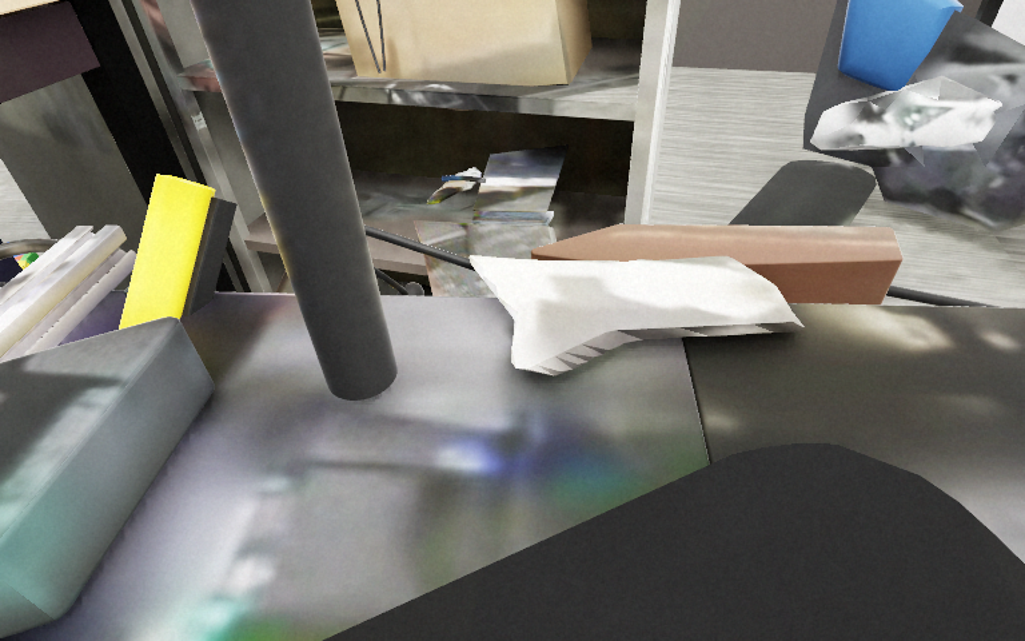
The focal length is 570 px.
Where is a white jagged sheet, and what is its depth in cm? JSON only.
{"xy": [642, 302], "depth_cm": 24.7}
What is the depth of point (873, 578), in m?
0.15
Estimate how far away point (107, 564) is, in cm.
18.5
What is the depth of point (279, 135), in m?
0.16
